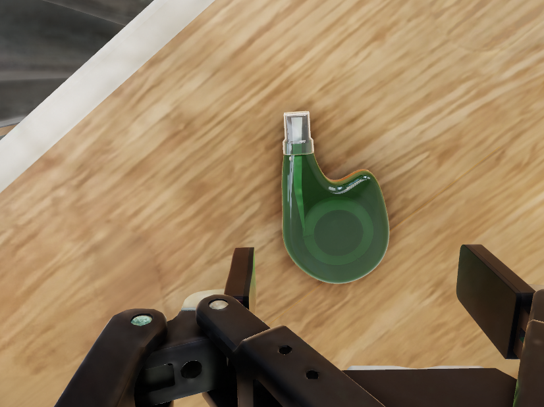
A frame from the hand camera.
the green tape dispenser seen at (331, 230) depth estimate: 8.1 inches
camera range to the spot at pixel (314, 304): 9.3 inches
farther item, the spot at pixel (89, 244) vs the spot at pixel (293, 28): the spot at pixel (89, 244)
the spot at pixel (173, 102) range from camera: 8.1 inches
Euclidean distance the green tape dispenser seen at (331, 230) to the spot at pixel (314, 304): 2.1 inches
